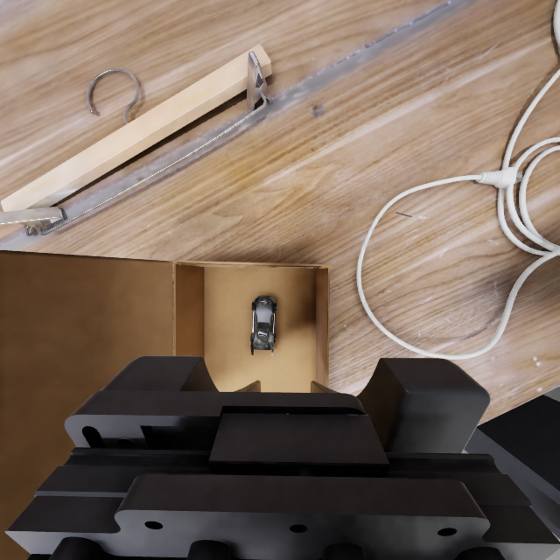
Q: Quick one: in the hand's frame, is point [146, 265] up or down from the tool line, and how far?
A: 0.092 meters up.
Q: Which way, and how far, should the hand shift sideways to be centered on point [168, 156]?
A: 0.146 meters left.
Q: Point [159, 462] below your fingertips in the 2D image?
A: Yes.
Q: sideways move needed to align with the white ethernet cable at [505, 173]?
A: 0.251 meters right.
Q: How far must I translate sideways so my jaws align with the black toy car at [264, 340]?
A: 0.023 meters left.
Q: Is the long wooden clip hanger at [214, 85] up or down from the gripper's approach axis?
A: Up.
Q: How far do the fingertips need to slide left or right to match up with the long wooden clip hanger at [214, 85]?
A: 0.080 meters left.
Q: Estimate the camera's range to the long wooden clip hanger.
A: 0.201 meters.
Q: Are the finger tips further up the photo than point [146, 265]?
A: No.
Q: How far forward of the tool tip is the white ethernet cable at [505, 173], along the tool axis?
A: 0.131 meters.
